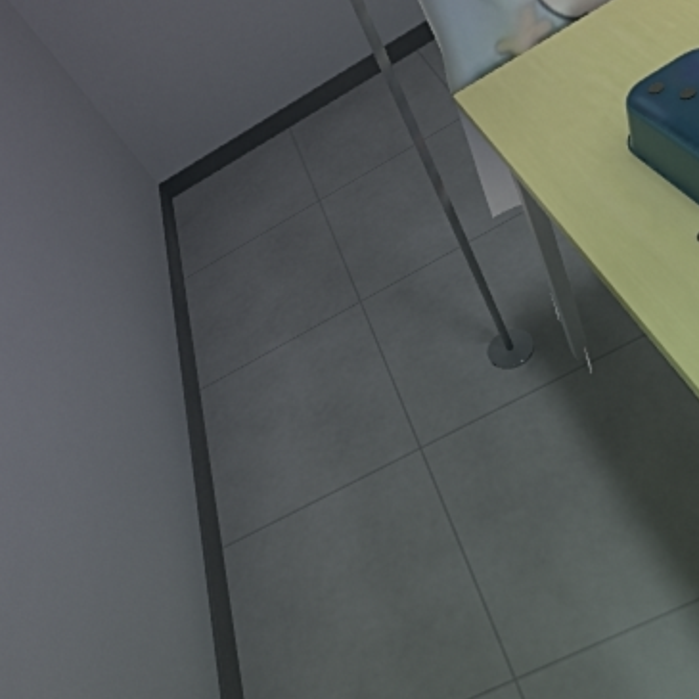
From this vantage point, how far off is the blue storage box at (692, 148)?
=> 2.8 ft.
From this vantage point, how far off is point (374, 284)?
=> 7.3 ft.
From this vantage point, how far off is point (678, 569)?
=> 4.4 ft.
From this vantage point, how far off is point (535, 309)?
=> 6.2 ft.
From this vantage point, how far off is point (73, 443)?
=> 4.9 ft.
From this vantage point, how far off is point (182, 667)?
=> 4.7 ft.
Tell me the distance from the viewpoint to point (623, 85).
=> 3.6 ft.
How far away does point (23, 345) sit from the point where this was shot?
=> 5.0 ft.
